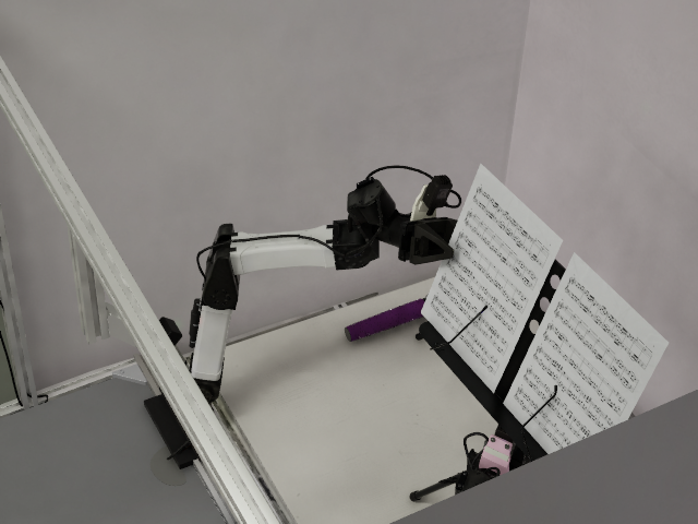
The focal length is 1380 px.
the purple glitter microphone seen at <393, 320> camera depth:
2.9 meters.
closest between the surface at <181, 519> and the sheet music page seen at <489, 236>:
The sheet music page seen at <489, 236>.
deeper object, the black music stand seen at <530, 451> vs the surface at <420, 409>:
The surface at <420, 409>.
